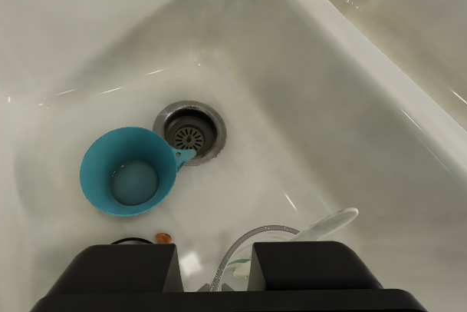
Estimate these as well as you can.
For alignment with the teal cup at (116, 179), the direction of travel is left.
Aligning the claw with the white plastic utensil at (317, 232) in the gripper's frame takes 6.2 cm to the right and 3.4 cm up.
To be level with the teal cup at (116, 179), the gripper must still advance 15.0 cm.
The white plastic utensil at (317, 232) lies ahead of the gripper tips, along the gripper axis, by 0.8 cm.
